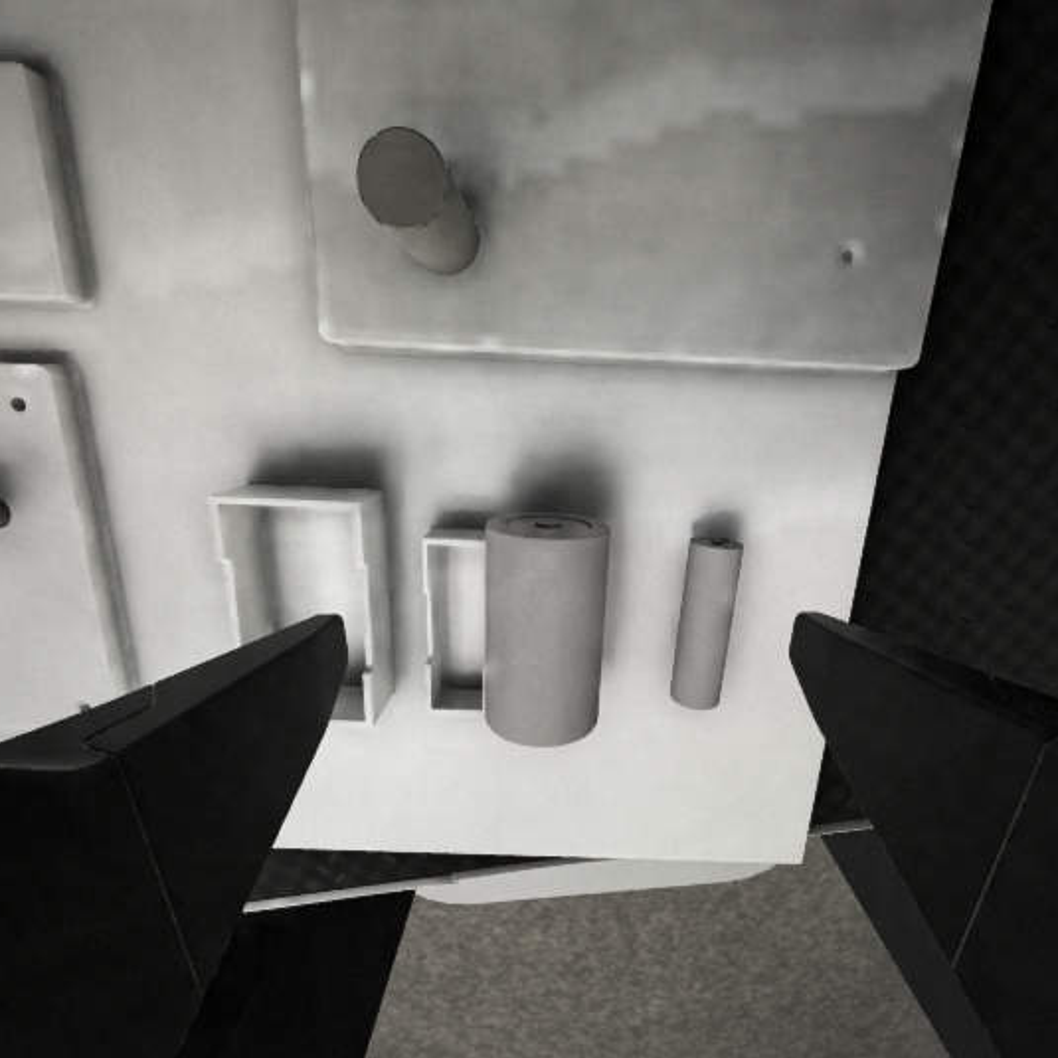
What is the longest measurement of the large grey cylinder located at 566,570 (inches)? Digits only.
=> 2.5
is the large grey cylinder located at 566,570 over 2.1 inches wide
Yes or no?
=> no
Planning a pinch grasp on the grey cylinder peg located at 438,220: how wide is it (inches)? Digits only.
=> 0.6
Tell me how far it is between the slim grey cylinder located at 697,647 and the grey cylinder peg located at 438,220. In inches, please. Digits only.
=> 4.8
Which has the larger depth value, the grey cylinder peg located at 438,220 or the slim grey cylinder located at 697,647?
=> slim grey cylinder
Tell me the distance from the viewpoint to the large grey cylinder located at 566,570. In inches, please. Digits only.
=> 5.4
